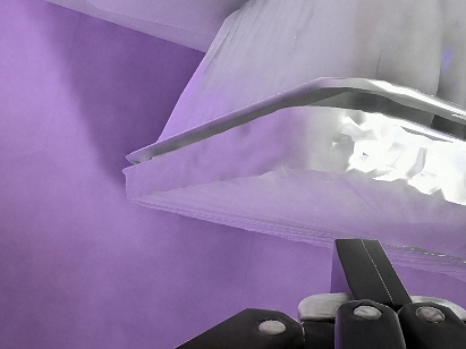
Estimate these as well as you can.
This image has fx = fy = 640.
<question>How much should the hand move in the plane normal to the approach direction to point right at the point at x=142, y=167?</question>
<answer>It's 3.4 inches to the left and 1.3 inches down in the gripper's frame.</answer>
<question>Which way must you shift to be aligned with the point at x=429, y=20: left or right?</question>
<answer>The answer is right.</answer>
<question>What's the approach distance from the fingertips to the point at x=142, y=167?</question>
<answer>8.3 inches in the pointing direction.</answer>
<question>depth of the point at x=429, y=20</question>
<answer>8.9 inches from the camera.</answer>
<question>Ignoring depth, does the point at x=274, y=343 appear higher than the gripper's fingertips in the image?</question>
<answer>No.</answer>
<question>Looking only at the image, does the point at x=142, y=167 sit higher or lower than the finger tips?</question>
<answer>In the image, the point at x=142, y=167 appears higher than the finger tips.</answer>
